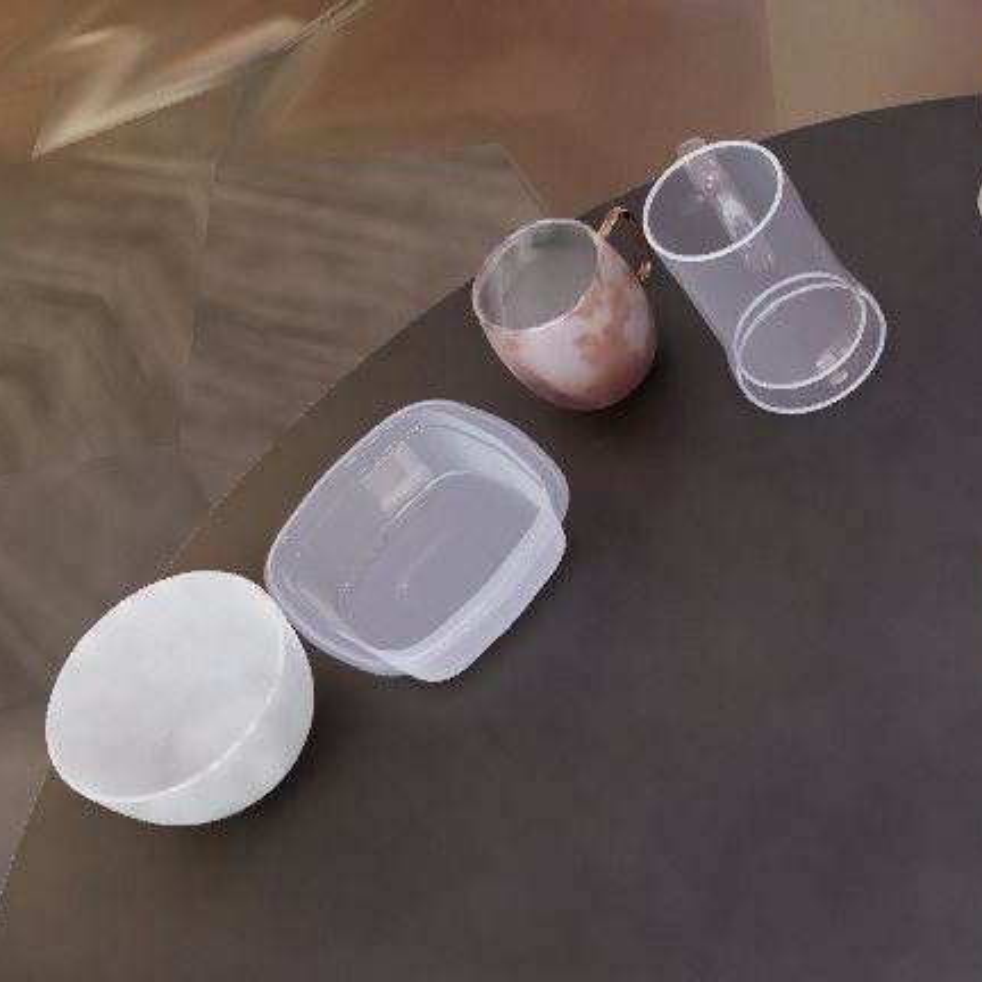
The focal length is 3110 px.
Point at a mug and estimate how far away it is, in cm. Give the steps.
Position in the image: (605, 326)
Edge pixels: (552, 218), (582, 408)
Size in pixels = √((582 - 552)² + (408 - 218)²) = 192 px
Real size ≈ 11.8 cm
Distance from the camera = focal length · real size / size in pixels = 3110 · 11.8 / 192 = 191.1 cm
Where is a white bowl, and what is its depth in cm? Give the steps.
Position in the image: (187, 723)
Edge pixels: (90, 798), (279, 610)
Size in pixels = √((279 - 90)² + (798 - 610)²) = 267 px
Real size ≈ 15.6 cm
Distance from the camera = focal length · real size / size in pixels = 3110 · 15.6 / 267 = 181.7 cm
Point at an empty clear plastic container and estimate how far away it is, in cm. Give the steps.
Position in the image: (426, 555)
Edge pixels: (319, 647), (529, 437)
Size in pixels = √((529 - 319)² + (647 - 437)²) = 297 px
Real size ≈ 17.6 cm
Distance from the camera = focal length · real size / size in pixels = 3110 · 17.6 / 297 = 184.3 cm
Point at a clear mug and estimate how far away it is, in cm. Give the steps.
Position in the image: (762, 308)
Edge pixels: (679, 160), (843, 395)
Size in pixels = √((843 - 679)² + (395 - 160)²) = 287 px
Real size ≈ 17.1 cm
Distance from the camera = focal length · real size / size in pixels = 3110 · 17.1 / 287 = 185.3 cm
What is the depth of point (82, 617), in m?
3.114
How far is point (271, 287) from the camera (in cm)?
328.3
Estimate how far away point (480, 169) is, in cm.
325.5
